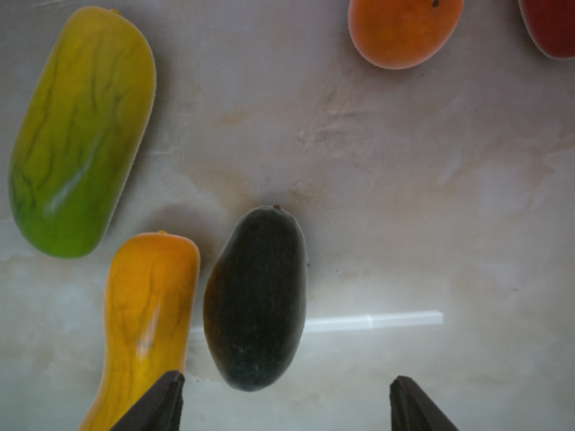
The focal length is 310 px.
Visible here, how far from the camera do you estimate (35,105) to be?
0.13 m

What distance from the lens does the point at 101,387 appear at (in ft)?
0.49

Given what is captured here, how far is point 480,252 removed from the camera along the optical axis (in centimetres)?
17.8

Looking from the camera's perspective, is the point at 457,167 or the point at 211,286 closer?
the point at 211,286

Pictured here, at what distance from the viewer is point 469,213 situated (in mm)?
177

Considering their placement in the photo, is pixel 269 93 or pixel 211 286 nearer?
pixel 211 286

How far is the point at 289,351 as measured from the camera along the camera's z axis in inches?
5.62

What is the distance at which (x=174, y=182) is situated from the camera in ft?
0.57

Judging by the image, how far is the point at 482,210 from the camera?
176 mm

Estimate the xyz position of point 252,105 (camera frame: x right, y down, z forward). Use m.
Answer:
(-0.019, -0.061, 0.172)

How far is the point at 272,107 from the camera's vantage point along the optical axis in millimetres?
172

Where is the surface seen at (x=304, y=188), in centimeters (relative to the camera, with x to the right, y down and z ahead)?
(0.9, -1.5, 17.5)

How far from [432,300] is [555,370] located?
0.263 ft

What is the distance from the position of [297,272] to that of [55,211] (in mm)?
115

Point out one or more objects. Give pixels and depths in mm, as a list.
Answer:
- dark avocado [260, 309]: 131 mm
- green yellow elongated fruit [74, 211]: 144 mm

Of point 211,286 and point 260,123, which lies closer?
point 211,286

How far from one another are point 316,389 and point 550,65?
0.720 feet

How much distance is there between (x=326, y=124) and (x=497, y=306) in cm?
14.0
